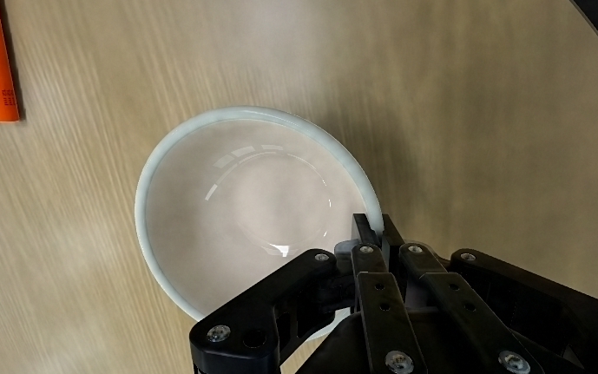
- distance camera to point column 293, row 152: 19 centimetres
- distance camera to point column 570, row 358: 9 centimetres
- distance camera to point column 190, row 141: 17 centimetres
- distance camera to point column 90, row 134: 28 centimetres
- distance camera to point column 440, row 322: 9 centimetres
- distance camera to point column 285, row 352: 10 centimetres
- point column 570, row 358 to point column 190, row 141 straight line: 17 centimetres
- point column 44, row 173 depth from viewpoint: 31 centimetres
